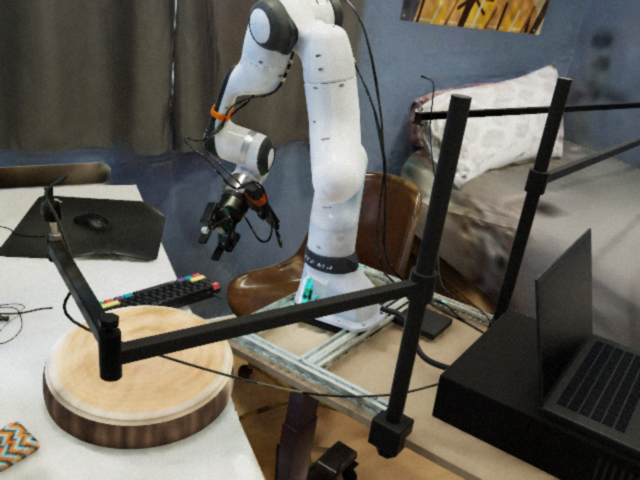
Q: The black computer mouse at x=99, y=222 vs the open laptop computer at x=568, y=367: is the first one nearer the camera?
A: no
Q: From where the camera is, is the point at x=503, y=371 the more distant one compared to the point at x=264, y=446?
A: no
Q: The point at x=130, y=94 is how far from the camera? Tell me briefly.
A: Its depth is about 204 cm.
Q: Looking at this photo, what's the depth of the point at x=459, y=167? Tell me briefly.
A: 256 cm from the camera.
